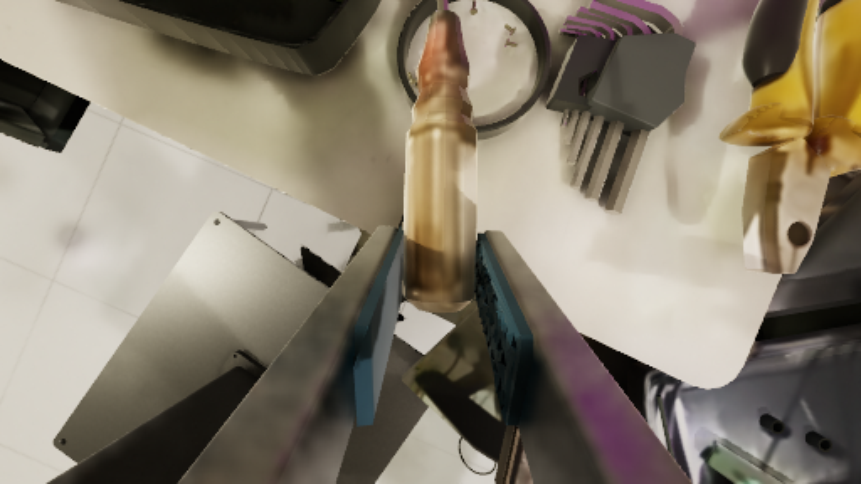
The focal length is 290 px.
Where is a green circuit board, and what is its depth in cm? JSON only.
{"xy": [730, 464], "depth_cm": 20.5}
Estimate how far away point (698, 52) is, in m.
0.173
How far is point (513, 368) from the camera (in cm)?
4.7
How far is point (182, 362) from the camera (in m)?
0.578
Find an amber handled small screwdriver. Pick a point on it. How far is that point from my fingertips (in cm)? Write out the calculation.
Where the fingertips would meet: pixel (439, 257), depth ≈ 9.6 cm
Amber handled small screwdriver: pixel (436, 194), depth ≈ 7.9 cm
Forward = object depth − fingertip depth = 7.9 − 9.6 = -1.7 cm
Right of the fingertips ≈ -0.1 cm
Down from the fingertips ≈ -1.8 cm
Distance = √(forward² + right² + down²) = √((-1.7)² + (-0.1)² + (-1.8)²) = 2.5 cm
